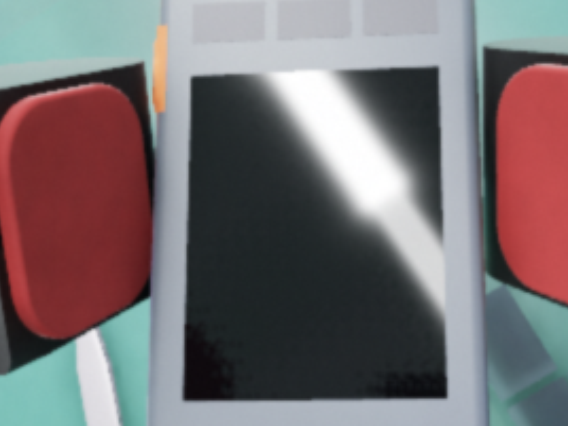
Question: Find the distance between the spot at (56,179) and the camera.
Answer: Roughly 13.0 centimetres.

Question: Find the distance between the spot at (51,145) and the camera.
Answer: Roughly 12.9 centimetres.

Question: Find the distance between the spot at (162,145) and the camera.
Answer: Roughly 15.1 centimetres.

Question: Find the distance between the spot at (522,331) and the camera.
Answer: Roughly 23.7 centimetres.

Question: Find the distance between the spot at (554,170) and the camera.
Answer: Roughly 13.1 centimetres.

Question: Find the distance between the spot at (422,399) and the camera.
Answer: Roughly 13.6 centimetres.

